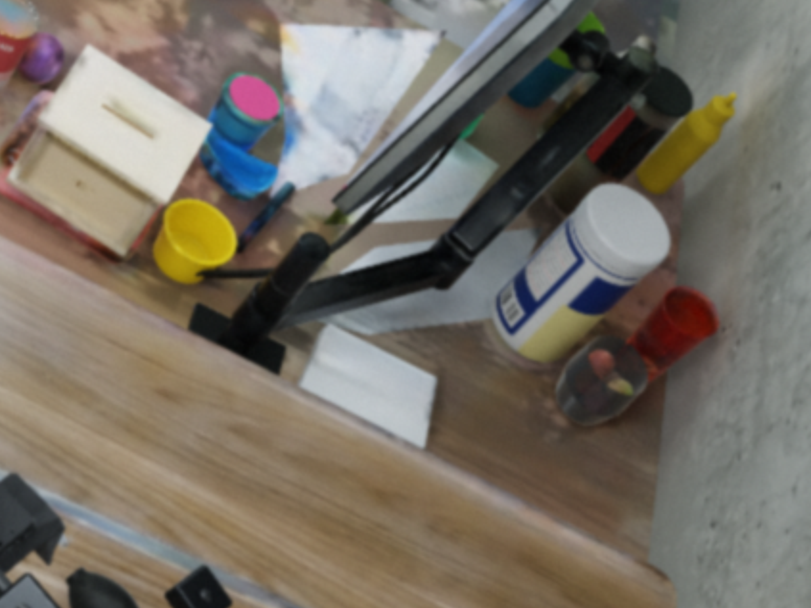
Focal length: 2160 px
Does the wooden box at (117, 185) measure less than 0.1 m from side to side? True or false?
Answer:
false
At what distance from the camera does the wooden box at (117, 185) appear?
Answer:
Roughly 2.16 m.
